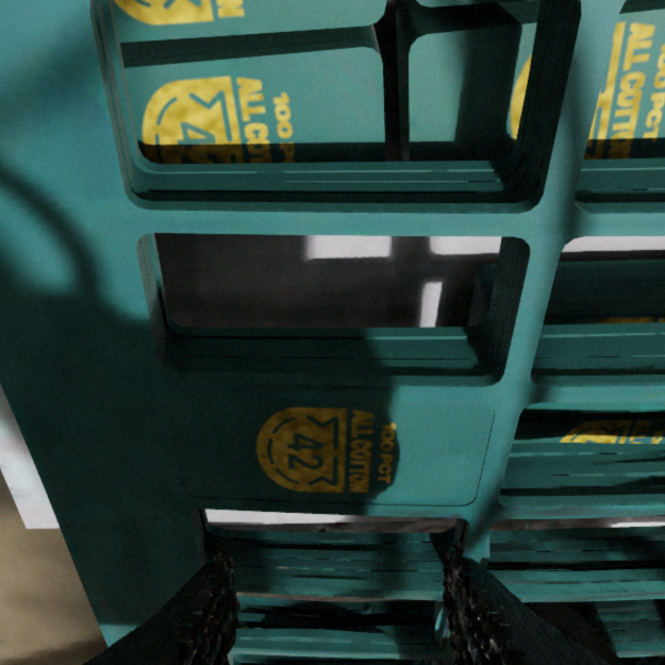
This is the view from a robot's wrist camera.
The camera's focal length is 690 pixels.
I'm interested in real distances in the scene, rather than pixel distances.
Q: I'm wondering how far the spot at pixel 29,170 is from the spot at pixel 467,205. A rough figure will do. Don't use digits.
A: Eight centimetres
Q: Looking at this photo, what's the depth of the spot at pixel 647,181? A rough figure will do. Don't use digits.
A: Fourteen centimetres
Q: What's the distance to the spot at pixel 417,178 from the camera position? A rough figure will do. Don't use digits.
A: Fourteen centimetres
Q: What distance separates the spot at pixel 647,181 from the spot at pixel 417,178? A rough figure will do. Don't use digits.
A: Five centimetres
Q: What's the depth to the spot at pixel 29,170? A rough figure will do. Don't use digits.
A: Thirteen centimetres
